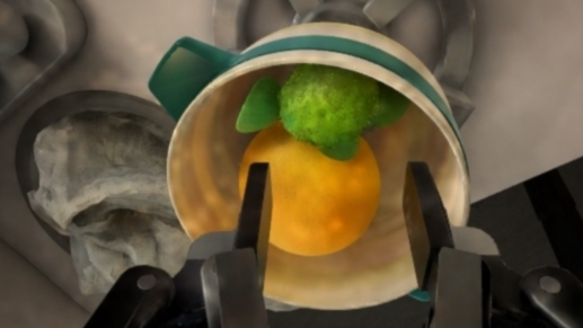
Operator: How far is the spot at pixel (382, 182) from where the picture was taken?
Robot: Around 9.5 inches.
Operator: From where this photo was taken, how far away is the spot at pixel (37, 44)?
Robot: I'd say 10.0 inches.
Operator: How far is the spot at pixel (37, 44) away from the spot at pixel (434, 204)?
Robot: Looks like 9.0 inches.
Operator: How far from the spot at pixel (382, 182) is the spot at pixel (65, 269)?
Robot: Around 10.7 inches.
